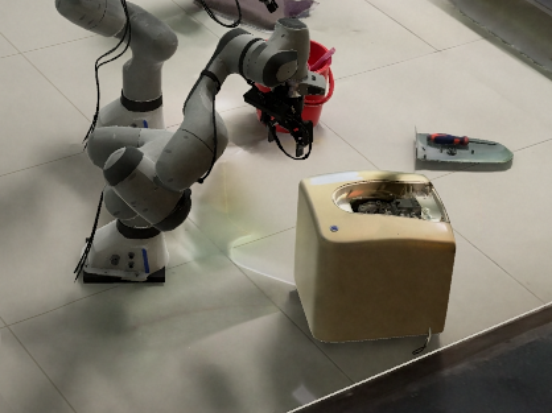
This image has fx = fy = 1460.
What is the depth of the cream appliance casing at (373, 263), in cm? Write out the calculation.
Physical size ~ 42.1 cm
Opposite edges: (369, 340), (379, 170)
Size in pixels = sqrt((379 - 369)**2 + (340 - 170)**2) = 170 px
Distance = focal length * physical size / size in pixels = 1460 * 42.1 / 170 = 361.6 cm
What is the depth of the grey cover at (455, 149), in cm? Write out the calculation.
Physical size ~ 28.1 cm
Opposite edges: (416, 141), (507, 161)
Size in pixels = sqrt((507 - 416)**2 + (161 - 141)**2) = 93 px
Distance = focal length * physical size / size in pixels = 1460 * 28.1 / 93 = 441.1 cm
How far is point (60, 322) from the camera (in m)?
3.543
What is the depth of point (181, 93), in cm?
446.3
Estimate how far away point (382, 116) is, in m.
4.472
